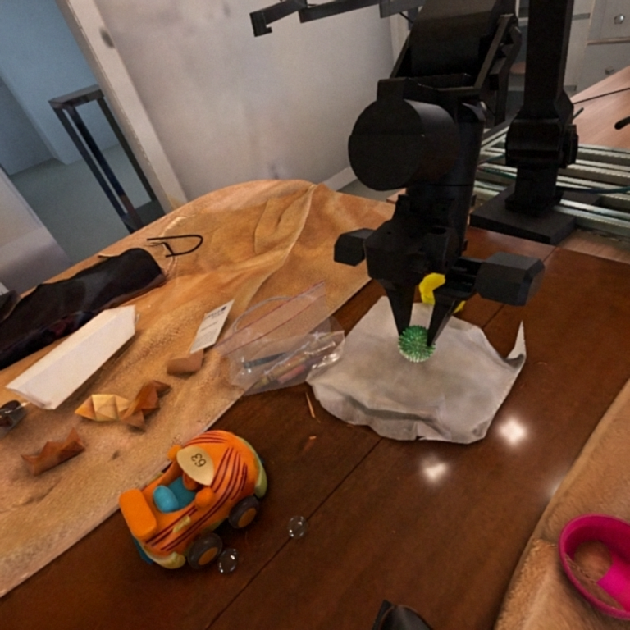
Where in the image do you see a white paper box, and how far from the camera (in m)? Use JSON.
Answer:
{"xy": [48, 385], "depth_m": 0.458}

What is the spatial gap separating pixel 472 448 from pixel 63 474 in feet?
1.43

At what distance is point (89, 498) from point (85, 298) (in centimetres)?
35.8

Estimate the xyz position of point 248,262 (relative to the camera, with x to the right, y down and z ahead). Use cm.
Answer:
(-11.5, -9.2, 68.0)

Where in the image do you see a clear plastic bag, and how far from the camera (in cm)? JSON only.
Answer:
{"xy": [278, 344], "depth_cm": 44.9}

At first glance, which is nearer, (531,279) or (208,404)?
(531,279)

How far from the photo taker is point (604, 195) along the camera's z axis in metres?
0.62

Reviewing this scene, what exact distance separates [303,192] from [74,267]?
0.52 m

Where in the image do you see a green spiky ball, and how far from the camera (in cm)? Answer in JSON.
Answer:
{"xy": [409, 344], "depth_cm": 39.5}

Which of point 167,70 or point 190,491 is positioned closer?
point 190,491

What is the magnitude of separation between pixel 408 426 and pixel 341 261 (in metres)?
0.18

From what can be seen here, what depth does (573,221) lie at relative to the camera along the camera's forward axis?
1.973ft

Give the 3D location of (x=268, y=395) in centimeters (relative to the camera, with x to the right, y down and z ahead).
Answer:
(-5.5, 9.6, 46.1)

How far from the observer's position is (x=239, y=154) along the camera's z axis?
2.10 metres

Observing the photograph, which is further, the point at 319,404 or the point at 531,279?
the point at 319,404

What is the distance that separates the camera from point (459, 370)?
415 millimetres

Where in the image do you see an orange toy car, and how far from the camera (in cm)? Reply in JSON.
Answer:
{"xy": [217, 480], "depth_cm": 33.1}

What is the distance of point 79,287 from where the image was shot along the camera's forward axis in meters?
0.65

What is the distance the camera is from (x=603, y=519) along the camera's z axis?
0.879 feet

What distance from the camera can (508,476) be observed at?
0.34 m

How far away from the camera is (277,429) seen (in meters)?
0.42
